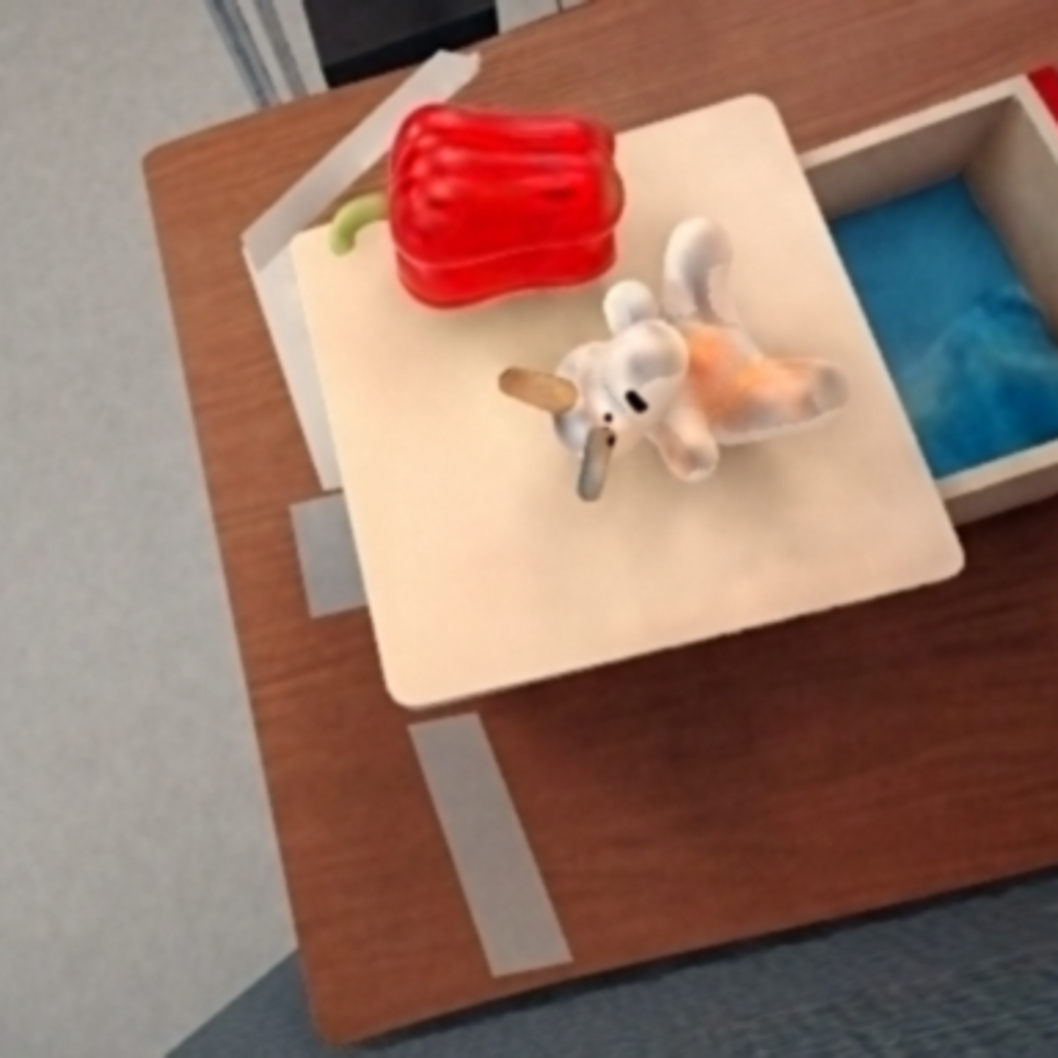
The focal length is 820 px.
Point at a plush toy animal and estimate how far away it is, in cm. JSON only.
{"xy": [670, 370], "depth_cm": 17.9}
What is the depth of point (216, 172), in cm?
39.2
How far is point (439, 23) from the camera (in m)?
0.698
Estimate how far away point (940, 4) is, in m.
0.354
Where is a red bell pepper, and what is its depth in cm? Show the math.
Position in the image: (494, 172)
Opposite edges: (355, 199), (619, 221)
Apparent size = √((619 - 355)² + (221 - 199)²) = 265 px
Physical size ≈ 6.9 cm
Distance from the camera = focal length × physical size / apparent size = 820 × 6.9 / 265 = 21.4 cm
